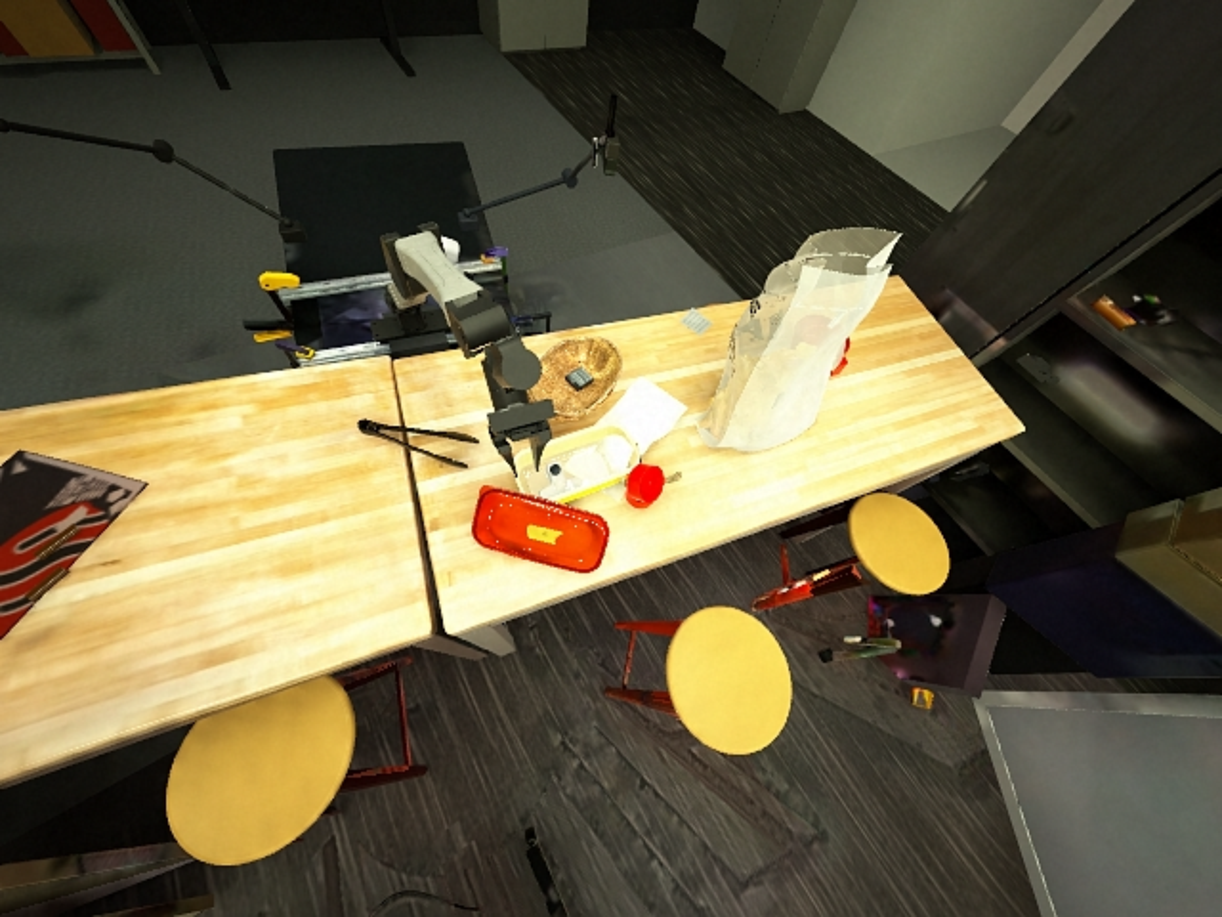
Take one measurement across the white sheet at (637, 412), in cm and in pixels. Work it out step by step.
True span: about 13.4 cm
Endpoints: (620, 397), (662, 436)
Span in pixels = sqrt((662 - 620)^2 + (436 - 397)^2) = 57 px
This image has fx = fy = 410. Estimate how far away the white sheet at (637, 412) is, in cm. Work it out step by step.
Depth = focal length * true span / span in pixels = 410 * 13.4 / 57 = 96.4 cm
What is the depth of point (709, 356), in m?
1.046
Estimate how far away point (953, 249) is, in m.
1.328
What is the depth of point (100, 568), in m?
0.639
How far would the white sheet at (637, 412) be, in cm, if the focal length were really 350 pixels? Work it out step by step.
Depth = focal length * true span / span in pixels = 350 * 13.4 / 57 = 82.3 cm
